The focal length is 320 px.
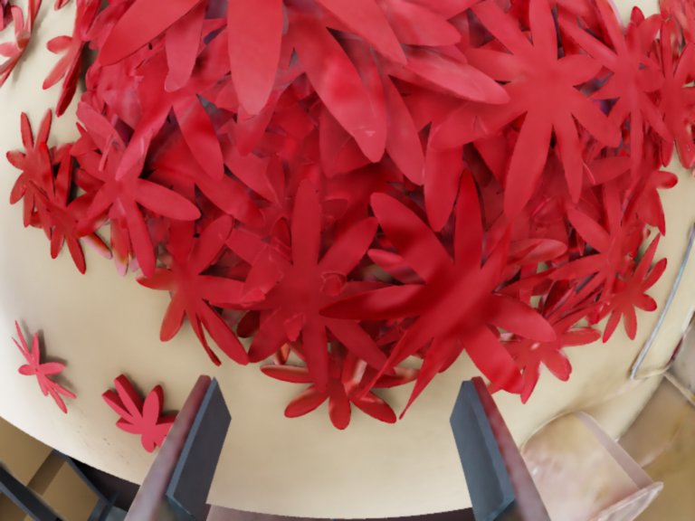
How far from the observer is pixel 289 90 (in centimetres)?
6.9

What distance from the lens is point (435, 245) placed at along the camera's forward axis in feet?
0.229

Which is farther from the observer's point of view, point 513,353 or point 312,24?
point 513,353

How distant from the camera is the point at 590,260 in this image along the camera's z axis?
92 millimetres

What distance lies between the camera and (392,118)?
0.063 m

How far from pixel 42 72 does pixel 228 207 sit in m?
0.125

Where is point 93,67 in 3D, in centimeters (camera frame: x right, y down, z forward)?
(-8.2, -6.2, 6.5)

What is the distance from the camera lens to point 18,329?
11.8 cm

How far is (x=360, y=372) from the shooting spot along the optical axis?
115 mm

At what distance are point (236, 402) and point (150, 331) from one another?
0.163 feet

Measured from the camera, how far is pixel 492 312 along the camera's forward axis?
75 mm

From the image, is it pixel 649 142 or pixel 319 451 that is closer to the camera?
pixel 649 142

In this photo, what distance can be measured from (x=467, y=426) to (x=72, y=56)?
199 mm

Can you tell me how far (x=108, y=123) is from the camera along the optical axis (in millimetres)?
65

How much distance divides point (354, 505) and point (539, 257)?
0.596 ft

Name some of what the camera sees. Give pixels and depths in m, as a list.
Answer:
- wire stand (681, 386): 0.106 m
- red cutout (156, 201): 0.081 m

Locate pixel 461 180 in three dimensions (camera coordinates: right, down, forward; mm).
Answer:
(27, -19, 69)

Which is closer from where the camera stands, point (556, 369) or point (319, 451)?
point (556, 369)
